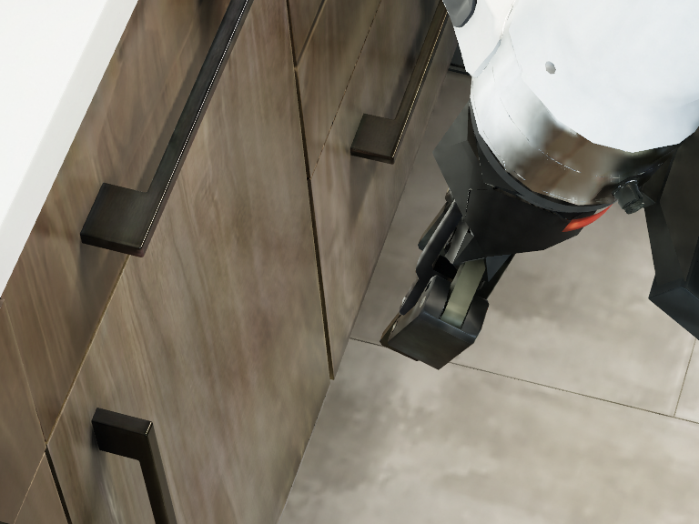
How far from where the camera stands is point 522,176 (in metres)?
0.978

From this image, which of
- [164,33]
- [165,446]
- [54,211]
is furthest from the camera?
[165,446]

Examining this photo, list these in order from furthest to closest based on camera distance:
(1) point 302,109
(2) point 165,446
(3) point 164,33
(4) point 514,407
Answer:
(4) point 514,407, (1) point 302,109, (2) point 165,446, (3) point 164,33

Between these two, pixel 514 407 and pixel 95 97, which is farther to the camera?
pixel 514 407

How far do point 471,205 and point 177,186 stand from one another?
0.428m

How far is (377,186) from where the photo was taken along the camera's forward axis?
6.443ft

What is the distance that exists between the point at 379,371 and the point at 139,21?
84.5 cm

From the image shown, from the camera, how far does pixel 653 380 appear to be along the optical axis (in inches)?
81.62

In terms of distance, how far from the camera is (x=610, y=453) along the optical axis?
203.7 centimetres

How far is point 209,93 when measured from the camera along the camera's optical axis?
4.339ft

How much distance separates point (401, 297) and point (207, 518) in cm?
49.7

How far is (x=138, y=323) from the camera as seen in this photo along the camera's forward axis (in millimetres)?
1414

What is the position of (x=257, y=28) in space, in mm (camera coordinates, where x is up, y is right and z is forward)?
(144, -57, 1512)

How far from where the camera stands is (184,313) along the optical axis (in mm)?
1502

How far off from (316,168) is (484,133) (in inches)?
30.22

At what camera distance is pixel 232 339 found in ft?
5.352

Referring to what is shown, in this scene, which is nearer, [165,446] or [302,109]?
[165,446]

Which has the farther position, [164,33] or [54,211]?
[164,33]

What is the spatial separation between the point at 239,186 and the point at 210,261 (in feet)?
0.186

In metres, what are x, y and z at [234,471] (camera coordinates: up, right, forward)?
(-0.148, -0.081, 1.722)

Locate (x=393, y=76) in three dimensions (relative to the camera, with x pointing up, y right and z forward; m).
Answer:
(0.146, 0.035, 1.928)

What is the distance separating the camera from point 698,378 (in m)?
2.072

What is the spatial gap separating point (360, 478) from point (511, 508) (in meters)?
0.128
